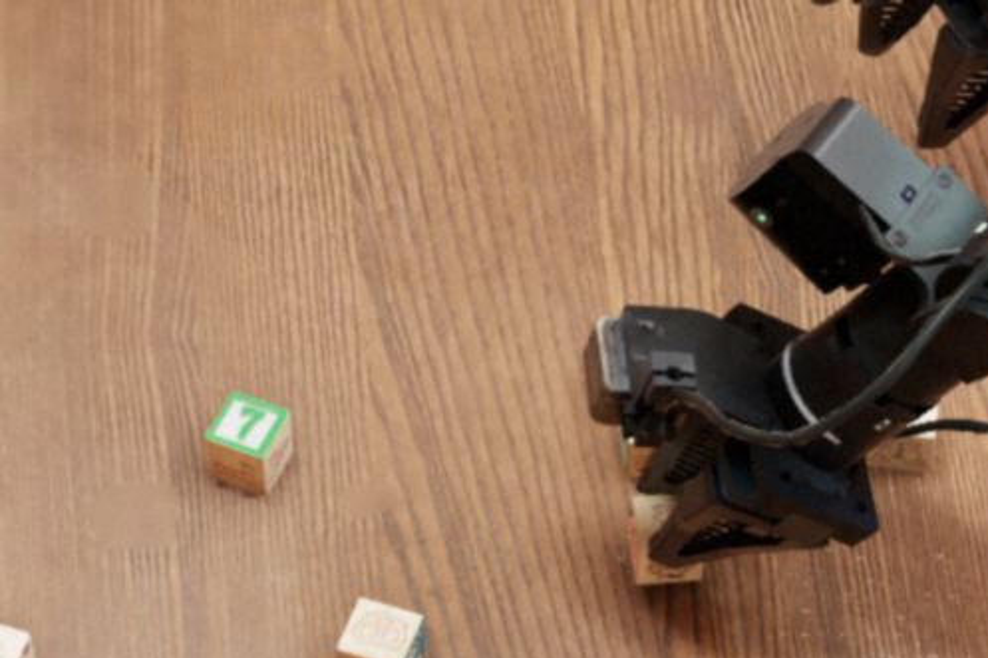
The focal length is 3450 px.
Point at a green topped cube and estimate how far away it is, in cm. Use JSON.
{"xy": [245, 454], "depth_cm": 156.6}
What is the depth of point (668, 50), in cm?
176.2
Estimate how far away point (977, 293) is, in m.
1.342
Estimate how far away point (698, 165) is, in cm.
171.6
